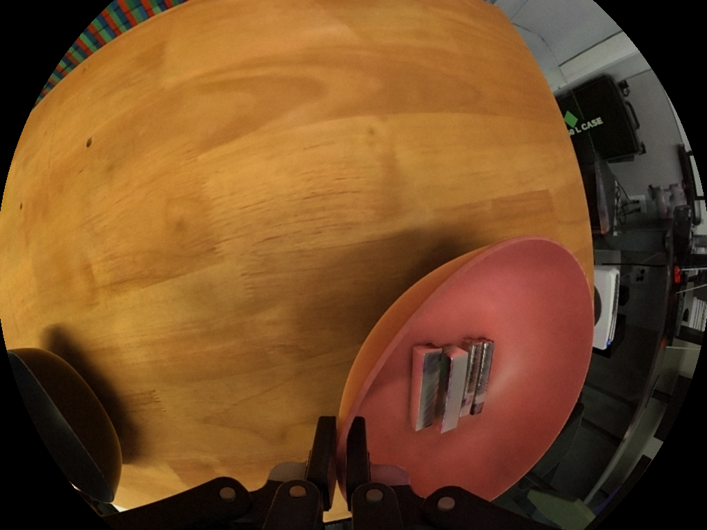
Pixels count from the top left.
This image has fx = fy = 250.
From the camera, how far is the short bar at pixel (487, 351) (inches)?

5.4 in

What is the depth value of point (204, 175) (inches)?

5.3 in

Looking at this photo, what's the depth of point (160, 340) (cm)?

13.4 cm

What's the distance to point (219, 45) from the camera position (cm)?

12.4 cm

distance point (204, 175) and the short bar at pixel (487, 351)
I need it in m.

0.219 m

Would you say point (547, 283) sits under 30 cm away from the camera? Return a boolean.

true

